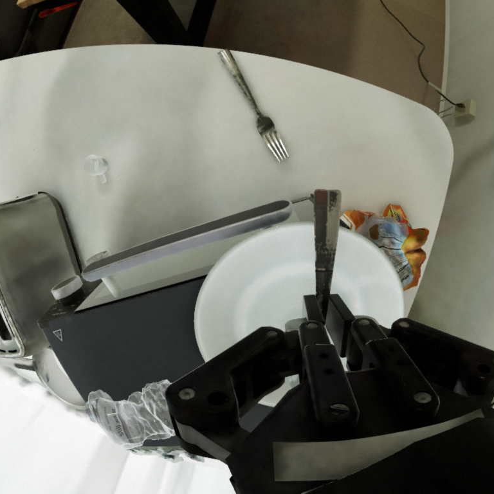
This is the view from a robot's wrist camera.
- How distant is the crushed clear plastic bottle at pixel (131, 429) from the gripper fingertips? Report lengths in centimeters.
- Approximately 23.3cm.
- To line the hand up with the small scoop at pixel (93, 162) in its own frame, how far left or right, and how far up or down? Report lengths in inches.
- In the gripper's own frame, pointing the fingers straight at the small scoop at pixel (93, 162) calls for a shift of 12.7in left and 4.9in up.
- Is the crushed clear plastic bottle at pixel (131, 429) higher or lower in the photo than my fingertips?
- The crushed clear plastic bottle at pixel (131, 429) is lower in the photo.
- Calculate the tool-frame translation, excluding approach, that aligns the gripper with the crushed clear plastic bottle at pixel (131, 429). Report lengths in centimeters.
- It's 17.2cm left and 15.5cm down.
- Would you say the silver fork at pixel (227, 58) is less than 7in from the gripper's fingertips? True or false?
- false
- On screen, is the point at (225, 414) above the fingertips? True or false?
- False.
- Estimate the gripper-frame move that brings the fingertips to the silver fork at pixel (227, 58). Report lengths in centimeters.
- Move the gripper 9.4cm left, 27.5cm up and 26.2cm forward.
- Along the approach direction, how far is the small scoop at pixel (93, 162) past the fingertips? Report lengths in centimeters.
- Roughly 26.2cm ahead of the tips.
